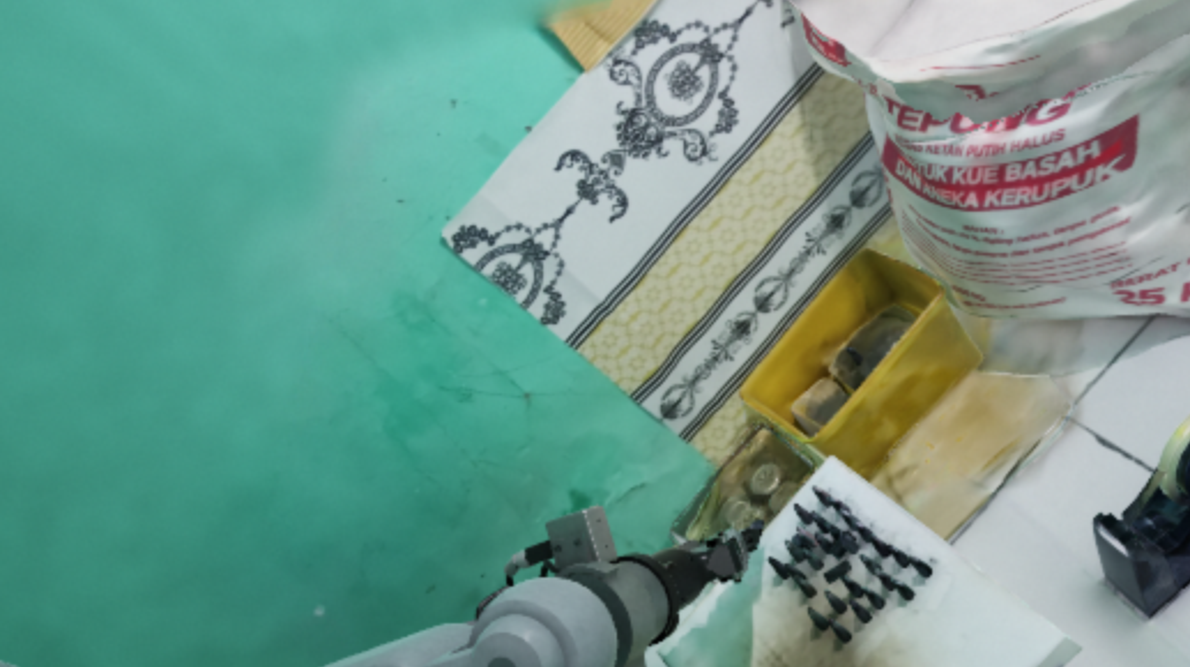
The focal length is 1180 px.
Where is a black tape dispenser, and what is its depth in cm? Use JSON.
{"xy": [1172, 541], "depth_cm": 92.7}
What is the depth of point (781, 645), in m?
1.001
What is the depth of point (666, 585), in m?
0.863
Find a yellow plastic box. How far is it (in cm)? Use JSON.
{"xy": [928, 346], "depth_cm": 117.2}
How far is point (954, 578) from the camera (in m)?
0.946
